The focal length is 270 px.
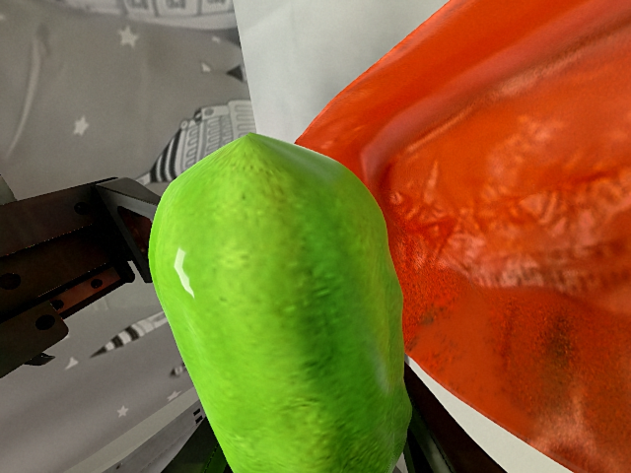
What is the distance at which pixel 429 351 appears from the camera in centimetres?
19.2

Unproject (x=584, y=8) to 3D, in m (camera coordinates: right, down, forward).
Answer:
(0.108, -0.092, 0.108)

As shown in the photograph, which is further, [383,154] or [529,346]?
[383,154]

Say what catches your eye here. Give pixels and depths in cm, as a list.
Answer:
- green vegetable (284, 230): 3.6 cm

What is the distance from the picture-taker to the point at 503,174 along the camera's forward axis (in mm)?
175

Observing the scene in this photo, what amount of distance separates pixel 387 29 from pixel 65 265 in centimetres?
26.7

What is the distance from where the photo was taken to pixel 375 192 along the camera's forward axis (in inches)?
10.66

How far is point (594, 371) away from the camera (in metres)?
0.142

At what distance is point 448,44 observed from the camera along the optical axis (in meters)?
0.112

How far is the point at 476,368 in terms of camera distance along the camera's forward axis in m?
0.175

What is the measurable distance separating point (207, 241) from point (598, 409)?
20.1 centimetres

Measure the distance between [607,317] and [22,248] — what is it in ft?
0.981

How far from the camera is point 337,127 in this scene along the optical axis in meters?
0.190

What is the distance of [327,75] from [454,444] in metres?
0.307

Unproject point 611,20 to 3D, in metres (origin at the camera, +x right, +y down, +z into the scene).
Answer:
(0.131, -0.096, 0.118)

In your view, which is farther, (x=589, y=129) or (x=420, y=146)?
(x=420, y=146)

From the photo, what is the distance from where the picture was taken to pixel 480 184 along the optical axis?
7.41 inches

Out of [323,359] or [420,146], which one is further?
[420,146]
